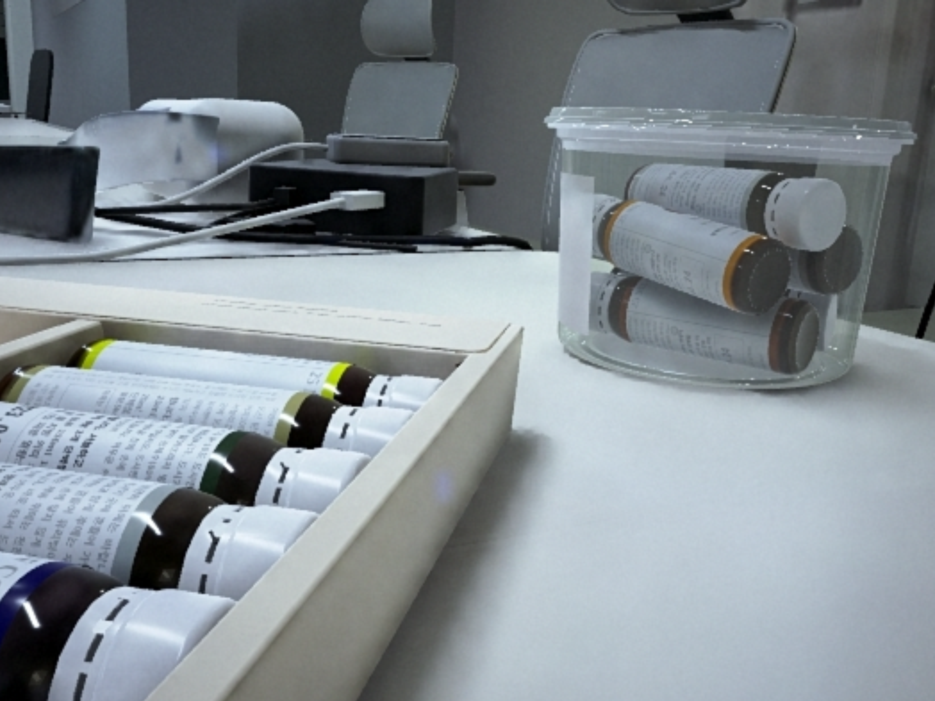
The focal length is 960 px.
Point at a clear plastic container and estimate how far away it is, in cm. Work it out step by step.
Position in the image: (637, 238)
Endpoints: (558, 250), (870, 265)
Size in the image = sqrt((870 - 558)^2 + (265 - 250)^2) = 312 px
True size: about 9.5 cm
Distance = focal length * true size / size in the image = 960 * 9.5 / 312 = 29.2 cm
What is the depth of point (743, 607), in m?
0.158
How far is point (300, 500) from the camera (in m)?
0.140
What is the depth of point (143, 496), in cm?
12.5
